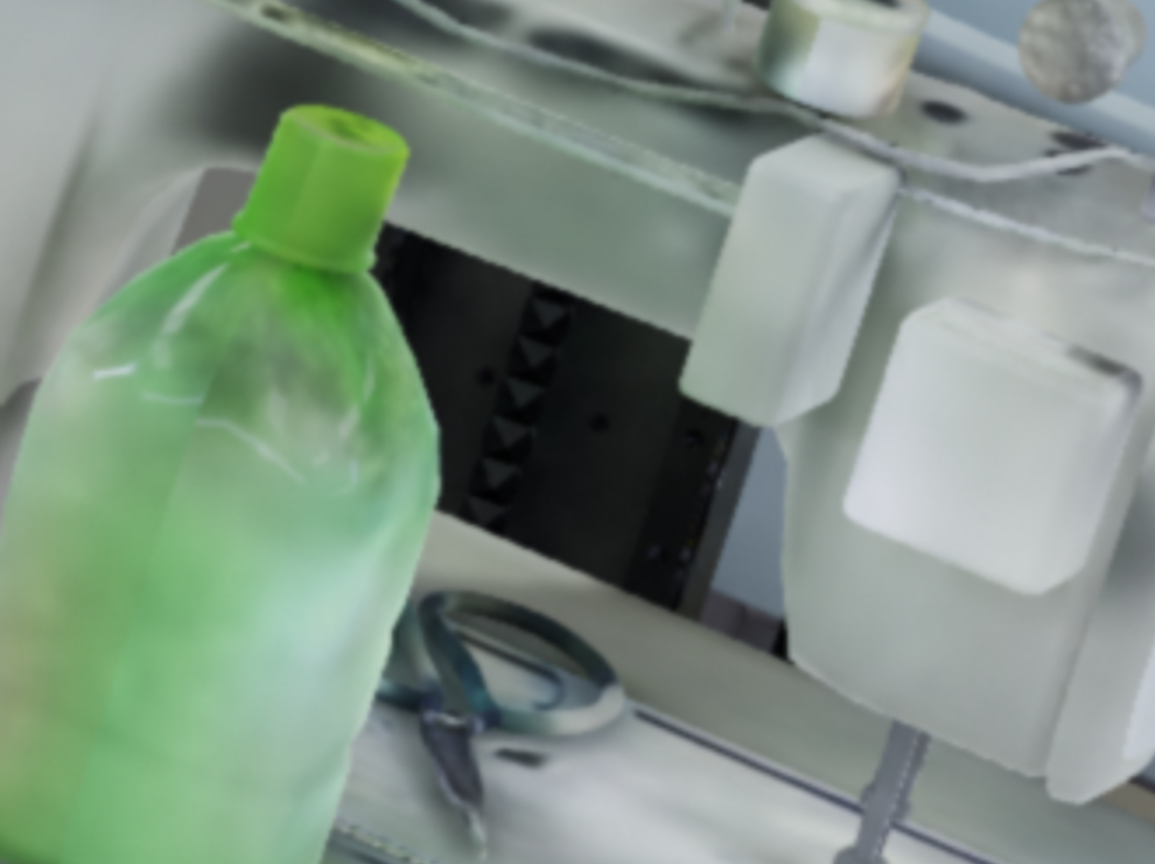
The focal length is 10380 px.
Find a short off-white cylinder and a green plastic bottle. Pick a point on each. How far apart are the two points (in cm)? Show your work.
Short off-white cylinder: pixel (806, 43), depth: about 267.2 cm
Green plastic bottle: pixel (103, 750), depth: about 261.5 cm
Offset in the image plane: about 25.7 cm
Depth offset = 267.2 - 261.5 = 5.7 cm
Straight-line distance = sqrt(offset in the image plane^2 + depth offset^2) = sqrt(25.7^2 + 5.7^2) = 26.3 cm
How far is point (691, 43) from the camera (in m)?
2.704
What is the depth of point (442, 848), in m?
2.736
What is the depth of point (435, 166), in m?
2.728
